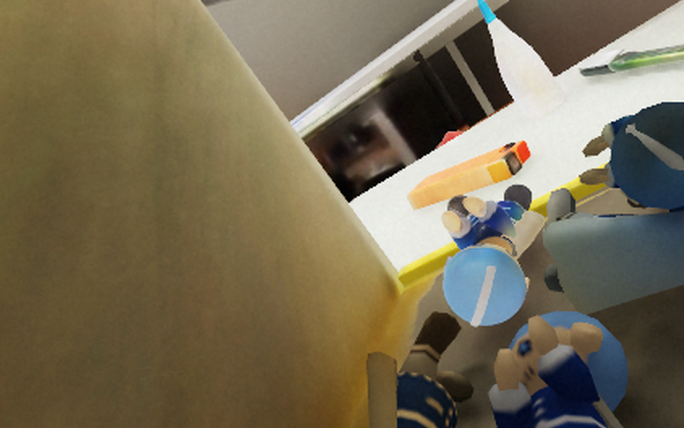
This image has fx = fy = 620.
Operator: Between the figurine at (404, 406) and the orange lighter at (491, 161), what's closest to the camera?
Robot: figurine
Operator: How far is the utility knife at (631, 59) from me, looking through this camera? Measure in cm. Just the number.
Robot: 34.5
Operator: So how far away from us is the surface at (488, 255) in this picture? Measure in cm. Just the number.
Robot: 17.7
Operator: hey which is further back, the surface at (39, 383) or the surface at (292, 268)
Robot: surface at (292, 268)
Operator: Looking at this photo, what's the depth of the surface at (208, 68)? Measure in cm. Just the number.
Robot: 22.4
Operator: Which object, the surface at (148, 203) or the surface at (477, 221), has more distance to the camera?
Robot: surface at (477, 221)
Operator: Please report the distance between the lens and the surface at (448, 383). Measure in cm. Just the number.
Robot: 15.7
